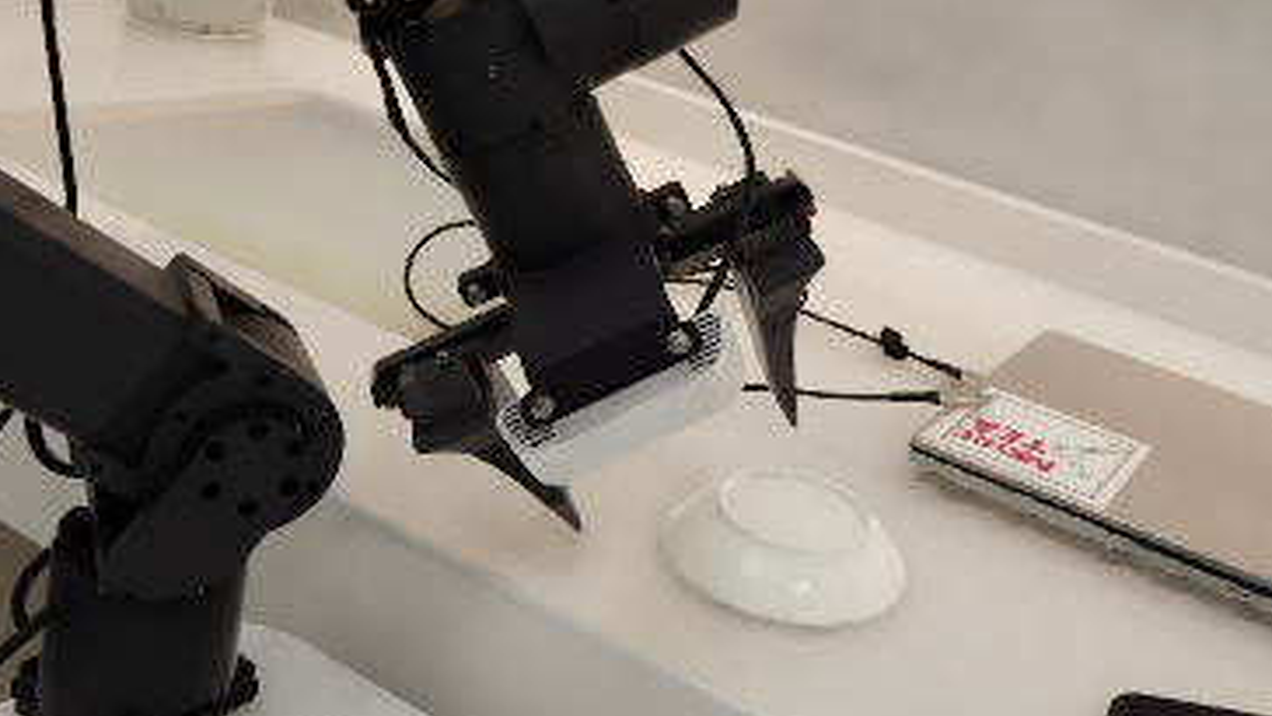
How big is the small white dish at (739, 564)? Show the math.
Physical size ≈ 9.3 cm
Edges: (663, 546), (893, 546)
Size in pixels = 893 − 663 = 230 px
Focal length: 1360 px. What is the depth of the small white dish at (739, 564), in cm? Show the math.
Depth = focal length × physical size / size in pixels = 1360 × 9.3 / 230 = 55.0 cm
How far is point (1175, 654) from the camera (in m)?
0.547
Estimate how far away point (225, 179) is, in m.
0.904
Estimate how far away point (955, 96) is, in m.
1.035
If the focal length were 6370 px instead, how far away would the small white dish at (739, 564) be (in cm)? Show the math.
Depth = focal length × physical size / size in pixels = 6370 × 9.3 / 230 = 257.6 cm
